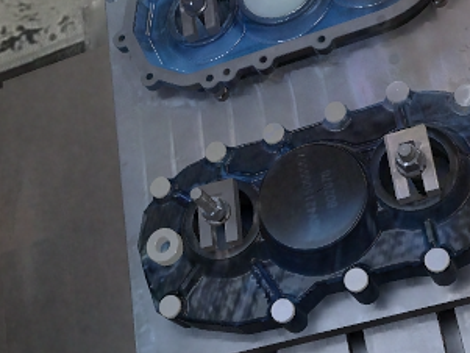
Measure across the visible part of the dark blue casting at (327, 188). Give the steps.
Real span ≈ 21.2 cm
Edges: (307, 125), (364, 304)
Span in the image = √((364 - 307)² + (304 - 125)²) = 188 px
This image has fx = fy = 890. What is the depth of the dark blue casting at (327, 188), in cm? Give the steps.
Depth = focal length · real span / span in the image = 890 · 21.2 / 188 = 100.4 cm
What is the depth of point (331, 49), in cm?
101.8
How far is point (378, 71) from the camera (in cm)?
102.4
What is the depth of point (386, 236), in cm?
91.1
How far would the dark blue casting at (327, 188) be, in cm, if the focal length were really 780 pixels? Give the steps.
Depth = focal length · real span / span in the image = 780 · 21.2 / 188 = 88.0 cm
